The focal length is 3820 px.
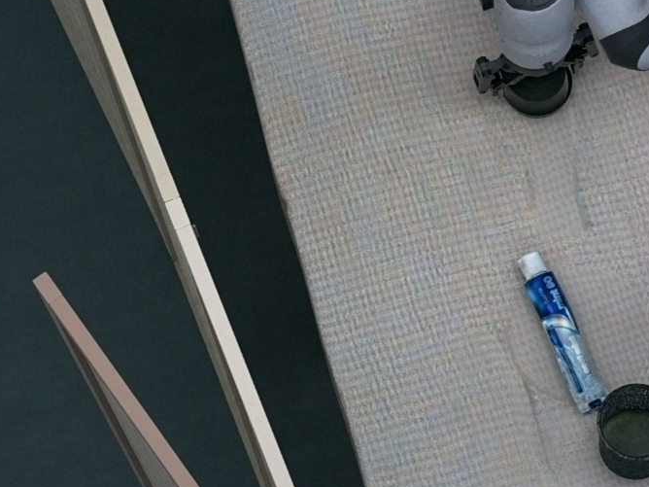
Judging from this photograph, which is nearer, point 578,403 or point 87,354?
point 87,354

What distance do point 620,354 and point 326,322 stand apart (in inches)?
13.52

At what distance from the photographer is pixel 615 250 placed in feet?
14.616

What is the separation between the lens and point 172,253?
5.141 metres

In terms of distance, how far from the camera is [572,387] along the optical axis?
438.8 cm

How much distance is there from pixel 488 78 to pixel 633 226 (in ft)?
0.838

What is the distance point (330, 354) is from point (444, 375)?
0.135 m

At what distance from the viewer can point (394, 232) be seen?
4.476 metres

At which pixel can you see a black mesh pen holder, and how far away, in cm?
(635, 453), 438.4 cm

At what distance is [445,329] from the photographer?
4440mm

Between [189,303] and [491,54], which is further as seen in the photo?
[189,303]

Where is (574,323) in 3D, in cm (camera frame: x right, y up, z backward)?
(28.9, -9.2, -441.0)

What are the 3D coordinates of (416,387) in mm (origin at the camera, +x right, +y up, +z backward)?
(106, -167, -4422)

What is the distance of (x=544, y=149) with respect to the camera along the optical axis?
14.745 feet

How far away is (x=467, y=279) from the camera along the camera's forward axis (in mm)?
4455

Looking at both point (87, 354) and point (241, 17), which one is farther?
point (241, 17)

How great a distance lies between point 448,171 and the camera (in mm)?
4493

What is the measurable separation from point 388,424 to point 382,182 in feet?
0.961
